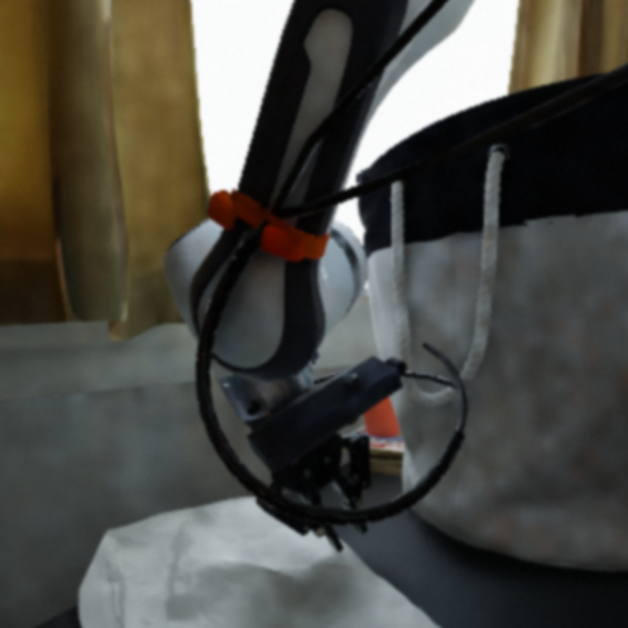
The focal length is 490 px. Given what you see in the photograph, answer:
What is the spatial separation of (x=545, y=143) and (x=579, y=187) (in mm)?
50

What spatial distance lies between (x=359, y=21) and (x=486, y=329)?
30.0 centimetres

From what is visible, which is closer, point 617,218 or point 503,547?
point 617,218

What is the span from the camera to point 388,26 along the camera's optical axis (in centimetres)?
26.7

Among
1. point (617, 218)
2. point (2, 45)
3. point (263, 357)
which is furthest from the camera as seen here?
point (2, 45)

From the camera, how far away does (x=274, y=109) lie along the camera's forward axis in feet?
0.930

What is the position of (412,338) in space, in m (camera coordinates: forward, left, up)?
(0.547, -0.108, -0.032)

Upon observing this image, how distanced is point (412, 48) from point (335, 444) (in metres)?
0.351

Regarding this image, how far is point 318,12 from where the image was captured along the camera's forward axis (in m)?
0.270

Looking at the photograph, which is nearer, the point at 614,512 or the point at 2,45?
the point at 614,512

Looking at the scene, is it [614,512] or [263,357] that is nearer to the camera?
[263,357]

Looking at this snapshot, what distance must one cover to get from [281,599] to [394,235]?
0.382m

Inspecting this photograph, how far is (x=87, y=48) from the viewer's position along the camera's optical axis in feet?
1.750

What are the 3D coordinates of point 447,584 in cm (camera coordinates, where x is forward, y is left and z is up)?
(45.6, -13.0, -26.8)

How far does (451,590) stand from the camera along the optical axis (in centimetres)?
44.6

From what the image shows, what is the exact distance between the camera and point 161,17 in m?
0.717

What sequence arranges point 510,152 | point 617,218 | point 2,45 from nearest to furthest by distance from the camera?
1. point 617,218
2. point 510,152
3. point 2,45

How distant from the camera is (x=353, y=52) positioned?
0.877 feet

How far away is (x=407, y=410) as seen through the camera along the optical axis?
1.843 ft

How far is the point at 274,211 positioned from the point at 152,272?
19.79 inches

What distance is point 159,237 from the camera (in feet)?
2.414

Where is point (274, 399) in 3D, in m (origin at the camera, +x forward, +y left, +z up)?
(0.438, 0.038, -0.082)

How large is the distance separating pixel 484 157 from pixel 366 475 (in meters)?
0.336
